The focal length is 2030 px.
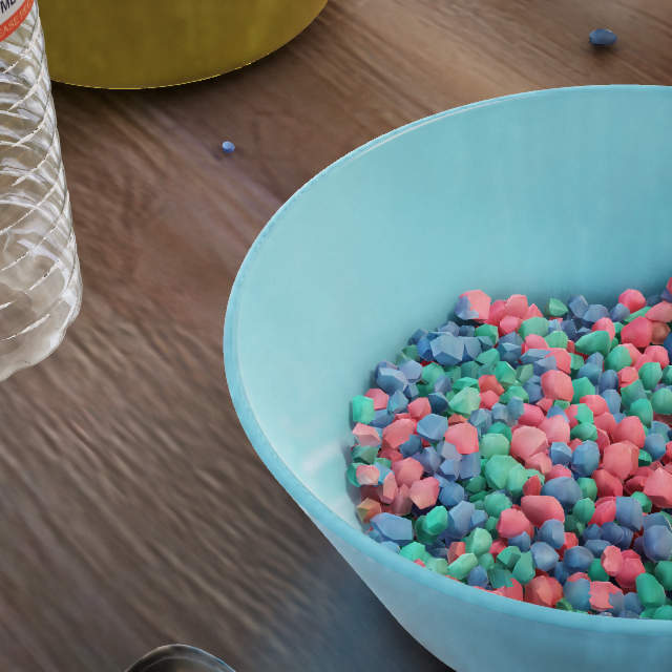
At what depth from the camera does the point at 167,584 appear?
0.469m

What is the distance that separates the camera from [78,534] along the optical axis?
48.2cm

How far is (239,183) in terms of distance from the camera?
0.586 metres

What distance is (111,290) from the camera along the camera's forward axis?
1.810 ft

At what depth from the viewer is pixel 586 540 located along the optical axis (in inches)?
17.76

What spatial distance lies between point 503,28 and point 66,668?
28.1 cm

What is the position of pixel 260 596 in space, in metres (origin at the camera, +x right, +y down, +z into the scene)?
(-0.017, 0.060, 0.464)

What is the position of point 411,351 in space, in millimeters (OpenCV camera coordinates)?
(18, 4, 487)

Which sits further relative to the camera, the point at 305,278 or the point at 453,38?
the point at 453,38

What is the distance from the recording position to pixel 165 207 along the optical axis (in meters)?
0.579

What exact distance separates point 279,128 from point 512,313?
135 mm

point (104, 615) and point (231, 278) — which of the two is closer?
point (104, 615)

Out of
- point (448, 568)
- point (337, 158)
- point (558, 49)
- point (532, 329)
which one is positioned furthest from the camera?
point (558, 49)

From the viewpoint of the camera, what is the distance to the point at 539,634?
37.5cm

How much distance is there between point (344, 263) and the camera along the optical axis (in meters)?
0.477

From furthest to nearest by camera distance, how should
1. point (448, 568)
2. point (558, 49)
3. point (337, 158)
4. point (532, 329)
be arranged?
point (558, 49) > point (337, 158) > point (532, 329) > point (448, 568)

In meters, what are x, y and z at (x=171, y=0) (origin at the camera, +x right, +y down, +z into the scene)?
(-0.047, -0.095, 0.577)

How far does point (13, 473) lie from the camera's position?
49.9 centimetres

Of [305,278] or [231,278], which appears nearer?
[305,278]

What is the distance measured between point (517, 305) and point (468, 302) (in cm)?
1.3

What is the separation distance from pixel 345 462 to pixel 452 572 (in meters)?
0.040

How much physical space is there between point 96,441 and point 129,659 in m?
0.072

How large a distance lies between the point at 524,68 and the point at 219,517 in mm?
207
